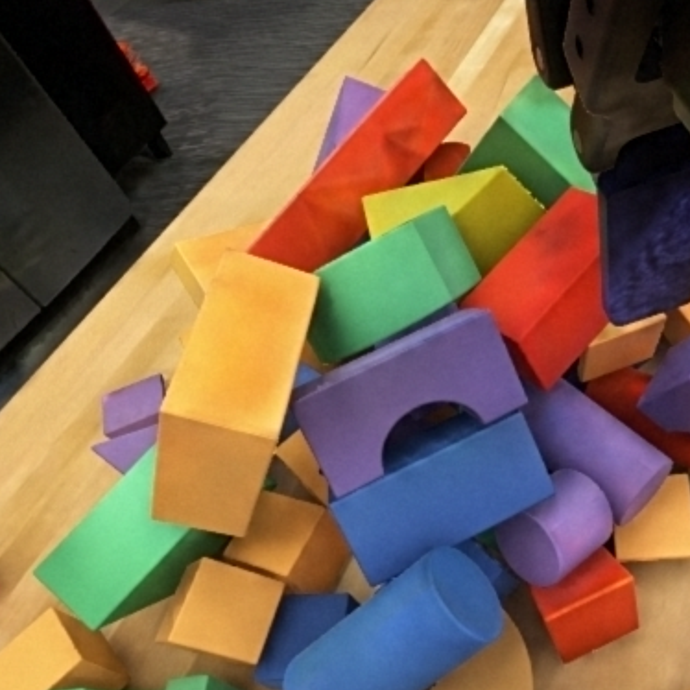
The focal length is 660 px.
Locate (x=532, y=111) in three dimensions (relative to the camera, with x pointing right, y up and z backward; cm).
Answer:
(9.0, 11.0, -30.8)

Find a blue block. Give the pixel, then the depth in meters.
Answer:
[421,508], 0.228 meters

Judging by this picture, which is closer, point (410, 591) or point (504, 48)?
point (410, 591)

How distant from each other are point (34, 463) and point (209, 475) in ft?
0.906

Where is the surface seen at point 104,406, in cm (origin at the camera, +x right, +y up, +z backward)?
(-14.2, -4.1, -44.8)

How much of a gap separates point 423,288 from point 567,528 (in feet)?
0.351

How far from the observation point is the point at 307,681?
0.227m

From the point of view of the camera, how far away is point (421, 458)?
22.8 centimetres

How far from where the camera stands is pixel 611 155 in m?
0.106

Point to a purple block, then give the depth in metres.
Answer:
(362, 399), 0.226 metres

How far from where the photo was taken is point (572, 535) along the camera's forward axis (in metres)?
0.229

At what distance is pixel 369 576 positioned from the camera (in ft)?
0.755

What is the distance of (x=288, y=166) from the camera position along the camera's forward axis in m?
0.613

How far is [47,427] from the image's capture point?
0.487 meters

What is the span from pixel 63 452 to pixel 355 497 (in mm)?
294

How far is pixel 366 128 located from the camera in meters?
0.366

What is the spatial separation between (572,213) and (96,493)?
32.0 centimetres
